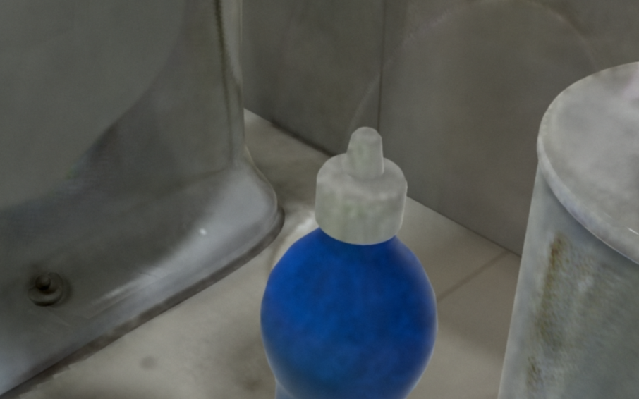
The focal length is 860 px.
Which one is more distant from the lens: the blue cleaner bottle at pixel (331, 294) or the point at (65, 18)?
The more distant is the point at (65, 18).

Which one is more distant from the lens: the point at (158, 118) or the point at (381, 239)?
The more distant is the point at (158, 118).

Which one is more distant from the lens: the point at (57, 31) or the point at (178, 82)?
The more distant is the point at (178, 82).

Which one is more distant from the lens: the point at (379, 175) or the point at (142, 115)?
The more distant is the point at (142, 115).

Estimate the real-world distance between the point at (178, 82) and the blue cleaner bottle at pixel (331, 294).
Roughly 0.371 m in a straight line.

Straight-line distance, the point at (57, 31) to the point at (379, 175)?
Straight line: 0.322 m.

